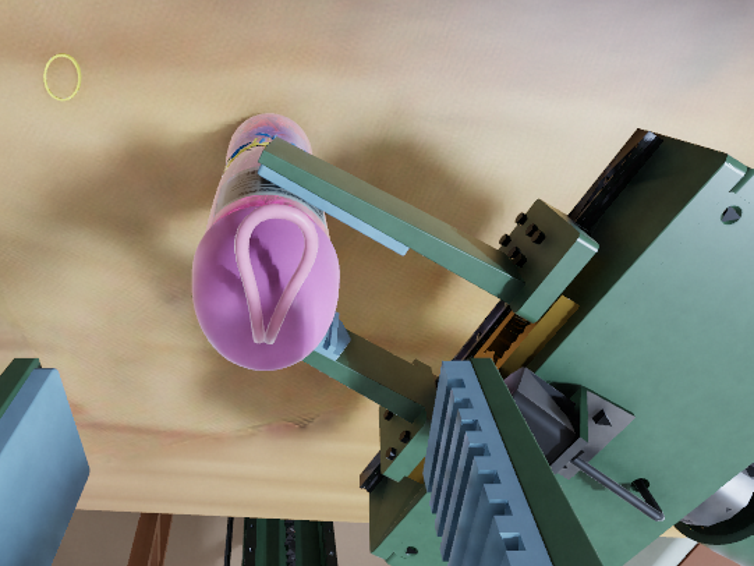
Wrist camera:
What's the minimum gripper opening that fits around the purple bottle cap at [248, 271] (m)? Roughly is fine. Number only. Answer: 0.03
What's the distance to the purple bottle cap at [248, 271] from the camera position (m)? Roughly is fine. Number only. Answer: 0.10
